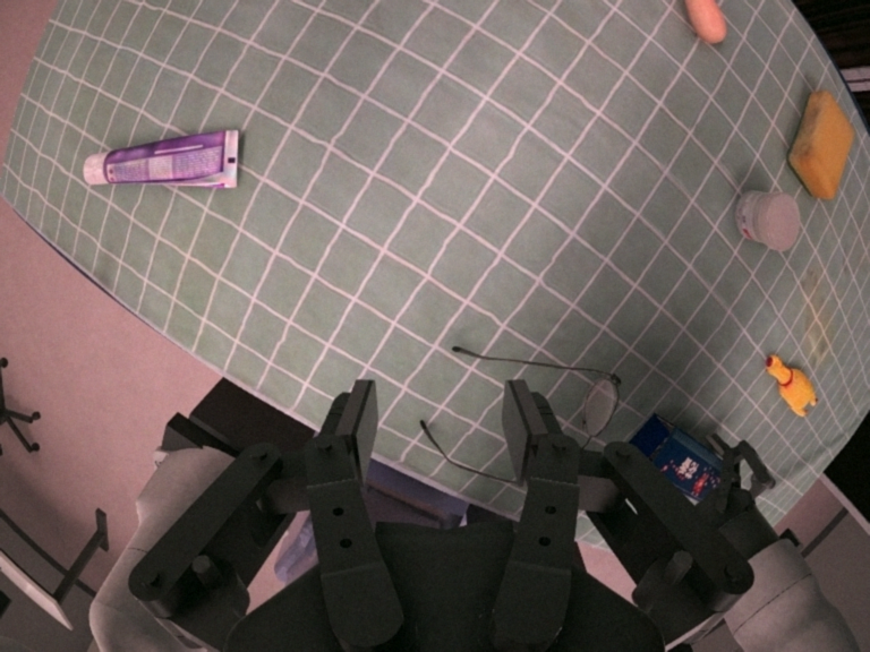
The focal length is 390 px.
For the fingertips to be even with the wire rimmed eyeglasses @ (600,397), the arm must advance 157 mm.
Lining my fingers up with the yellow sponge @ (821,137) takes a sideways move of 383 mm to the right.
Straight-line range from the fingertips to the small lidded jar @ (743,215): 335 mm.
For the jaws to point directly at the yellow sponge @ (821,137), the camera frame direction is up.
Viewed through the wrist-mounted camera, pixel (616,117) is displaced vertically from the gripper's boresight by 145 mm up.
